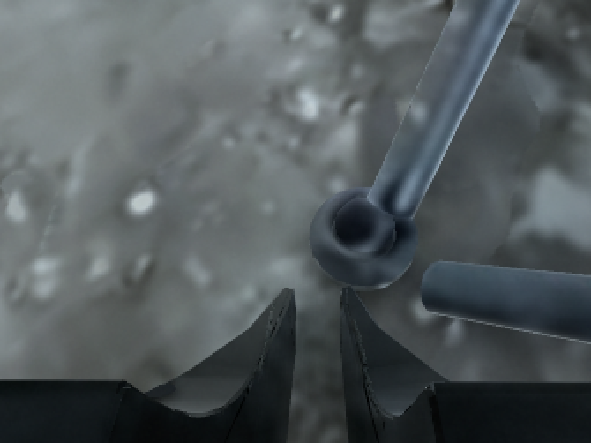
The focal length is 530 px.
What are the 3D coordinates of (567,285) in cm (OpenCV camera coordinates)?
(6.0, 1.4, 11.3)

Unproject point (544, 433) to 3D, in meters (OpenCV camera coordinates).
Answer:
(0.016, 0.013, 0.032)

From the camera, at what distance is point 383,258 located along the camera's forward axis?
0.520ft

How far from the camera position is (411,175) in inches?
5.79

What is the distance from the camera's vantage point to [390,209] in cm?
15.0

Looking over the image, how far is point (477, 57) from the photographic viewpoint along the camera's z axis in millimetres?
138

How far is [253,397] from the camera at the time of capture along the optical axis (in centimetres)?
8.5

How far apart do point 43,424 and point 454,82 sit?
13.0 cm

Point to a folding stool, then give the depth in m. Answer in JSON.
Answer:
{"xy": [380, 247], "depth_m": 0.154}

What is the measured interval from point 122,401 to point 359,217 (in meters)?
0.126

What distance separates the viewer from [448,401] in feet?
0.110

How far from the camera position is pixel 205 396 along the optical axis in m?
0.074

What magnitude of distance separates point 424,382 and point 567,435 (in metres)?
0.049

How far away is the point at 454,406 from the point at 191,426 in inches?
1.18

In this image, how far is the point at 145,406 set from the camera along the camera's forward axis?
0.041 meters
